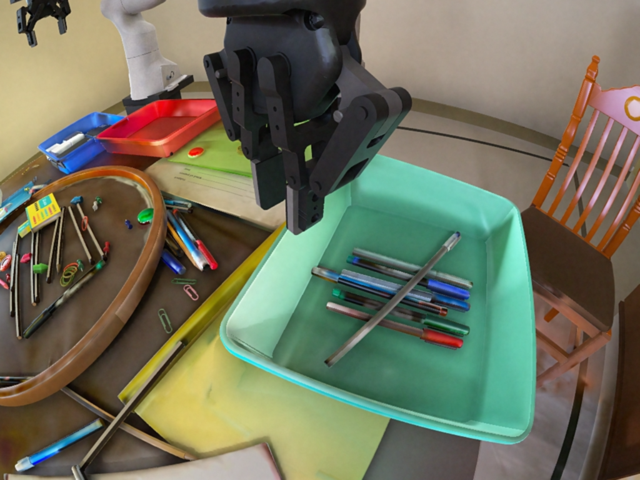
[request] Depth reading at the wooden pencil at pixel (175, 450)?
[reply] Approx. 183 mm
[request] Depth reading at the long pen at pixel (342, 350)?
[reply] Approx. 241 mm
[request] please estimate depth for the dark pen at pixel (54, 307)
[reply] Approx. 247 mm
[request] How far does the camera sit from the spot at pixel (560, 443)?
[reply] Approx. 666 mm
[request] the spot at pixel (425, 430) or the red bin at pixel (153, 124) nearer to camera
[reply] The spot at pixel (425, 430)
